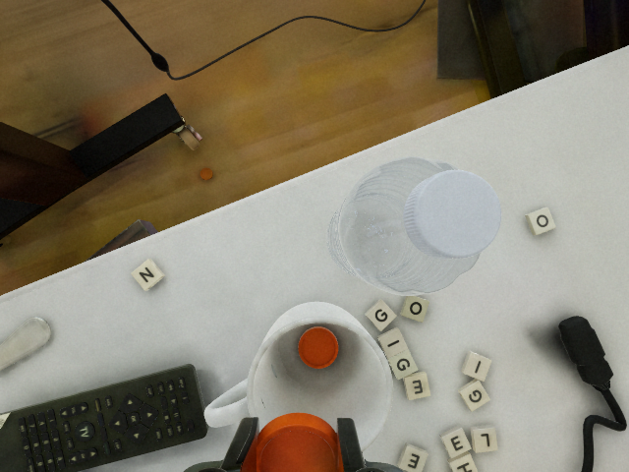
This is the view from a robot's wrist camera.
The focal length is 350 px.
The Euclidean distance from the black power cord at pixel column 596, row 372 to the surface at column 76, row 73 measures 118.4 cm.
The Euclidean distance from the surface at column 183, row 158 to the surface at column 293, row 284 measures 73.8 cm.
The Euclidean distance from the surface at column 144, row 180 to the silver spoon at pixel column 36, row 327 measures 69.4 cm.
